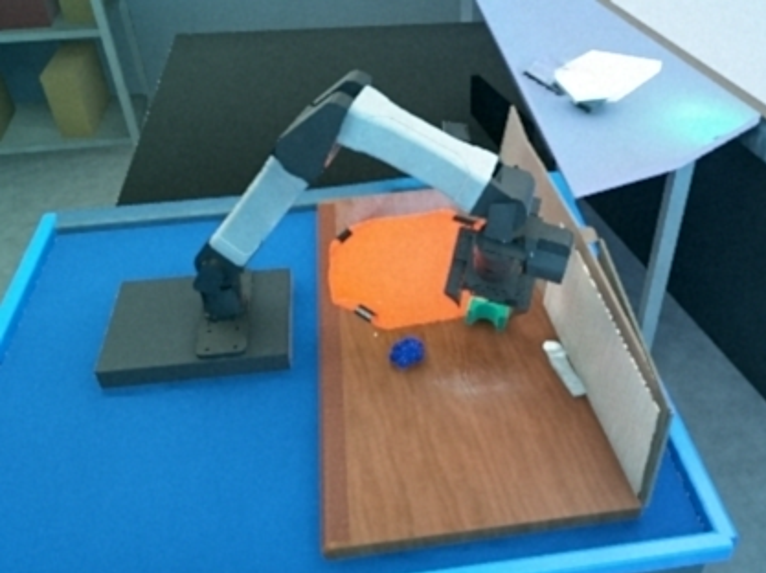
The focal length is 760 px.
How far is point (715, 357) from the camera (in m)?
2.198
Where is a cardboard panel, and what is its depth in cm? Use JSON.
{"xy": [605, 272], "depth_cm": 103.9}
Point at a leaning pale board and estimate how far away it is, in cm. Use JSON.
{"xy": [585, 324], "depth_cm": 105.6}
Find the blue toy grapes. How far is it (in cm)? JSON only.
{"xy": [406, 357], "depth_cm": 110.1}
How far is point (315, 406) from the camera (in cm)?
107.8
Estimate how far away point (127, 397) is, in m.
1.085
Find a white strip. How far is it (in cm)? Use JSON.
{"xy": [564, 371], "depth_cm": 109.7}
